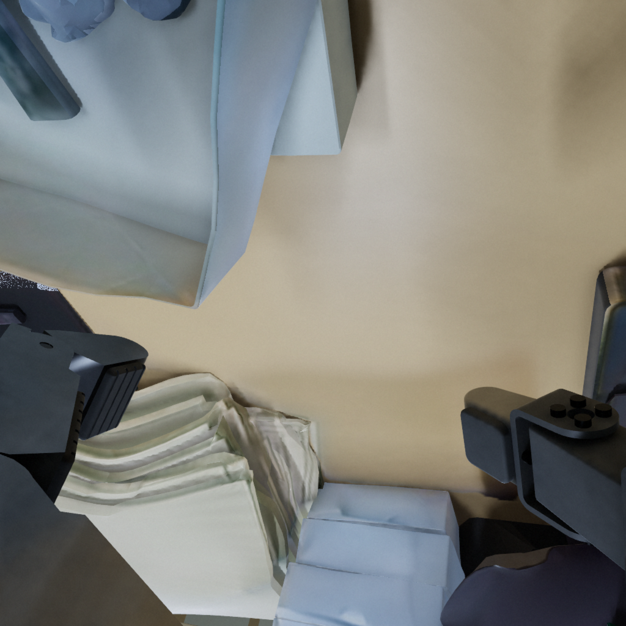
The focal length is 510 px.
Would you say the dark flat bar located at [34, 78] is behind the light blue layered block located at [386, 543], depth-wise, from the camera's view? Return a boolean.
false
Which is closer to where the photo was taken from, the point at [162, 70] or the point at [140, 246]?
the point at [162, 70]
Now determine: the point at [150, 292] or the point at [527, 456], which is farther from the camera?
the point at [150, 292]
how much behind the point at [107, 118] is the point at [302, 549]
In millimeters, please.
265 mm
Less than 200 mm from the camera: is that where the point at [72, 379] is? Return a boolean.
true
